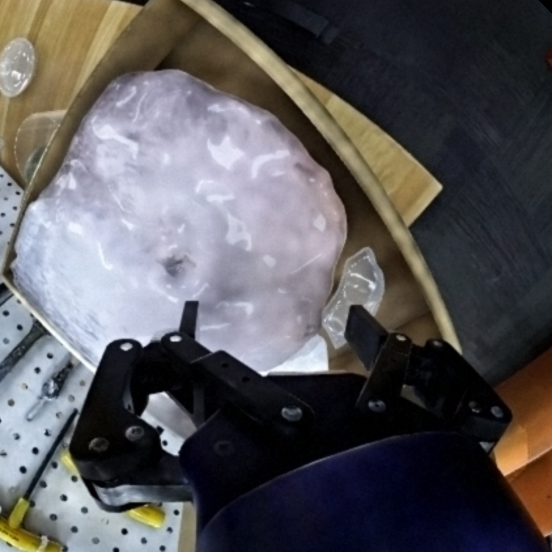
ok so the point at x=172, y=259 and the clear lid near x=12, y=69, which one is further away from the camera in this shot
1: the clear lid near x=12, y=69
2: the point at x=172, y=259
1
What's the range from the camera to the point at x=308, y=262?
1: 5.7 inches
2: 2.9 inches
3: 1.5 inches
1
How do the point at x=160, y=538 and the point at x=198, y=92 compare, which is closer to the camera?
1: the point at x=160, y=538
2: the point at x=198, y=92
2
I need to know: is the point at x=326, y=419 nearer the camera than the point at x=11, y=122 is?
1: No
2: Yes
2
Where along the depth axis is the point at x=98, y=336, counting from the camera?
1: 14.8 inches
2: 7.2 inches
2
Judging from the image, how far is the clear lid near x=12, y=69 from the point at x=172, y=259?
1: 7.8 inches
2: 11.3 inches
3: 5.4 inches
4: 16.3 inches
4
